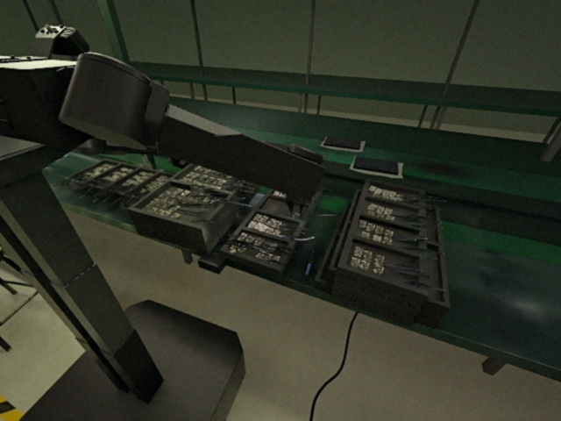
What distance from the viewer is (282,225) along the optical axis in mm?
956

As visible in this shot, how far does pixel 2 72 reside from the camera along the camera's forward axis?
37.6cm

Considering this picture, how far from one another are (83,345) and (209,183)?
0.658 m

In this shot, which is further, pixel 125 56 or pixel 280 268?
pixel 125 56

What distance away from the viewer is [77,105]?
358 mm

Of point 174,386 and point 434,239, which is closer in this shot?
point 434,239

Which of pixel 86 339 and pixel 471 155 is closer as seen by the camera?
pixel 86 339

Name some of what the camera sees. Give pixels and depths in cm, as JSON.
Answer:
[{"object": "dark grey divided tray", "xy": [133, 167], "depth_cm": 123.7}, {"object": "large dark grey tray", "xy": [188, 235], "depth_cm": 83.6}, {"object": "black rectangular panel", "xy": [375, 168], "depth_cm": 135.6}]

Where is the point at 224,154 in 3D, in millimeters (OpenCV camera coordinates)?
(-101, -101, 462)

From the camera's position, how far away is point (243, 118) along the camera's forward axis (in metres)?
2.130

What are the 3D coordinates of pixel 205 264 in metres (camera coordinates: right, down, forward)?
(-0.247, 0.178, 0.835)

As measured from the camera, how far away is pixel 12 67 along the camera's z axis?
14.75 inches

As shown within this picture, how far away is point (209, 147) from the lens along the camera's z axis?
1.472 feet

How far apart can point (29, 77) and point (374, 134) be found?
1872 millimetres

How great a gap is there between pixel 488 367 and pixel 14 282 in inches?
100.11

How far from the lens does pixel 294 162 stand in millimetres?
516

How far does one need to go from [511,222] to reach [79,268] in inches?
56.73

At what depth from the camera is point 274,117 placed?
217.2 centimetres
